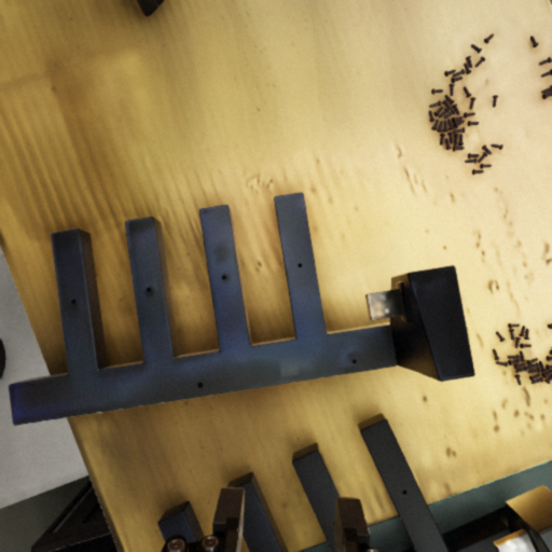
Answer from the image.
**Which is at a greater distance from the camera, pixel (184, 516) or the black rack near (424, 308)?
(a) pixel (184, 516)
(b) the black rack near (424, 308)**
a

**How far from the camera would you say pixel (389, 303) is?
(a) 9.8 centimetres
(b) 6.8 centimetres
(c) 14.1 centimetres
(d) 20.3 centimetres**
d

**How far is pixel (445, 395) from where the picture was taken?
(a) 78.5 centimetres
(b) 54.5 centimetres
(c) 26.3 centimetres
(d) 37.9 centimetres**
c

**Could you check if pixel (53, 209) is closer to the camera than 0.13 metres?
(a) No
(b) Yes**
a

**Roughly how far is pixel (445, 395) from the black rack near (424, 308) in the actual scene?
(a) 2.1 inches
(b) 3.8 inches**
b

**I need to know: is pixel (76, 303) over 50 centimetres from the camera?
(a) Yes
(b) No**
b

